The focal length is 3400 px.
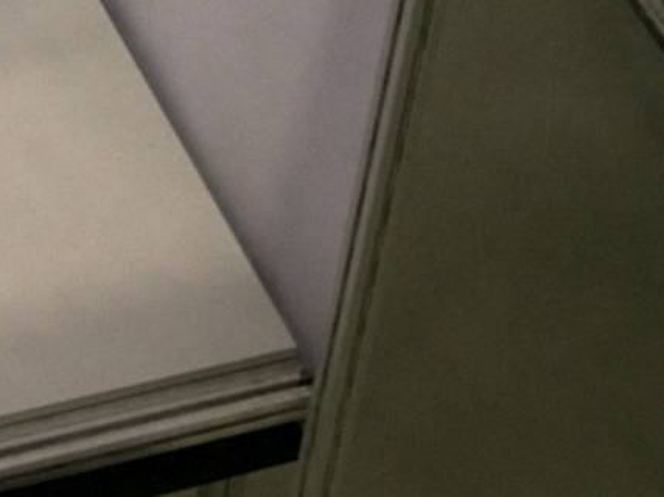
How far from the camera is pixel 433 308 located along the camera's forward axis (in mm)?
3896

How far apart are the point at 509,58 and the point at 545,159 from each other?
0.582ft

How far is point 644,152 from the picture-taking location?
412.6cm

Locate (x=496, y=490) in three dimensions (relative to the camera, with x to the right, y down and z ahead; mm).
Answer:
(180, 264, 3719)

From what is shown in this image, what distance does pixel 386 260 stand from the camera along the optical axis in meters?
2.606

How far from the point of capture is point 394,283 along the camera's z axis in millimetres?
3915

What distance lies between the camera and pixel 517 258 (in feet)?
13.027

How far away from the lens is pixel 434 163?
4.062 meters

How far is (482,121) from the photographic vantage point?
162.38 inches

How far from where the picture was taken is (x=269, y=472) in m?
3.691

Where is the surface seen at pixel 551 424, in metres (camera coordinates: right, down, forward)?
(0.244, 0.197, 3.797)

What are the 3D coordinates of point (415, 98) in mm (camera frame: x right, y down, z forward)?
(61, -109, 2482)

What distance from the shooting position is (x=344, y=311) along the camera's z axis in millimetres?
2640
